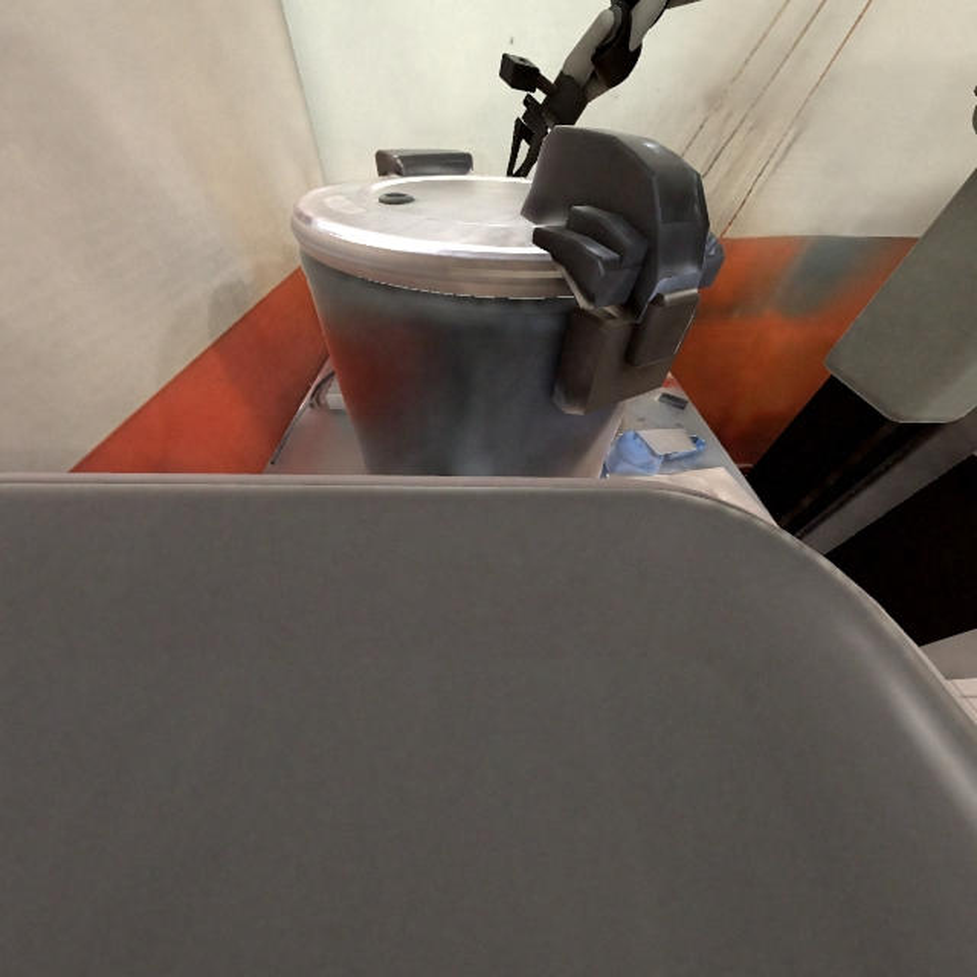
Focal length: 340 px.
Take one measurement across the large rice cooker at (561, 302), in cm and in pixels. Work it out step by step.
Actual span ≈ 31.5 cm
Edges: (323, 336), (712, 282)
Span in pixels = √((712 − 323)² + (336 − 282)²) = 393 px
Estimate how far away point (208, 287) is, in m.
0.449
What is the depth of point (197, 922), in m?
0.029
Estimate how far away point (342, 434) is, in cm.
62.6
